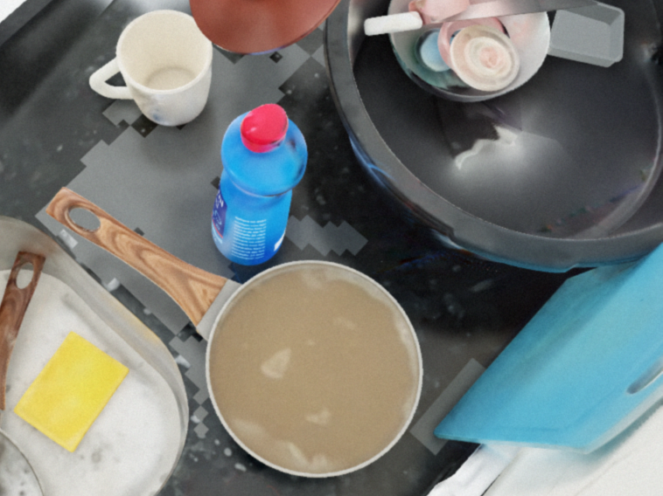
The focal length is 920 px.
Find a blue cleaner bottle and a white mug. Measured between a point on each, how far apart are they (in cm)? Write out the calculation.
Blue cleaner bottle: at (252, 175), depth ≈ 66.1 cm
White mug: at (176, 63), depth ≈ 91.4 cm
Difference across the image ≈ 13.5 cm
Depth difference = 91.4 - 66.1 = 25.3 cm
Straight-line distance = sqrt(difference across the image^2 + depth difference^2) = sqrt(13.5^2 + 25.3^2) = 28.7 cm
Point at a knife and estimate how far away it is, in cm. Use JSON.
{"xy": [512, 3], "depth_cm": 88.4}
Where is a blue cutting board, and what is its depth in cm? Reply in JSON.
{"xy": [600, 313], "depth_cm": 68.5}
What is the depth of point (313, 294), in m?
0.762
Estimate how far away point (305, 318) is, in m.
0.756
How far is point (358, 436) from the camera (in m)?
0.724
